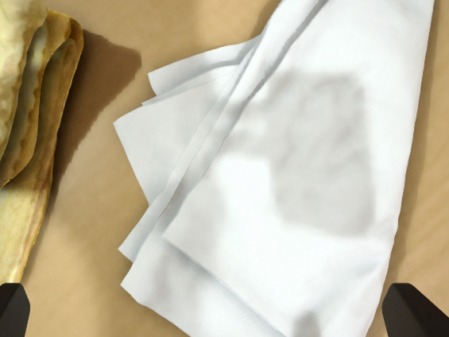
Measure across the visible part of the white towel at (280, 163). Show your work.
True size: about 15.3 cm
Opposite edges: (119, 138), (404, 182)
Size in the image = sqrt((404 - 119)^2 + (182 - 138)^2) = 288 px
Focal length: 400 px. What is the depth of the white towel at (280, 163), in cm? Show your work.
Depth = focal length * true size / size in the image = 400 * 15.3 / 288 = 21.2 cm
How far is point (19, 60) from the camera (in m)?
0.197
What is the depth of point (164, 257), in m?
0.214
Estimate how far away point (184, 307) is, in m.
0.212
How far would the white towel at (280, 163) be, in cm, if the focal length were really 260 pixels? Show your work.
Depth = focal length * true size / size in the image = 260 * 15.3 / 288 = 13.8 cm
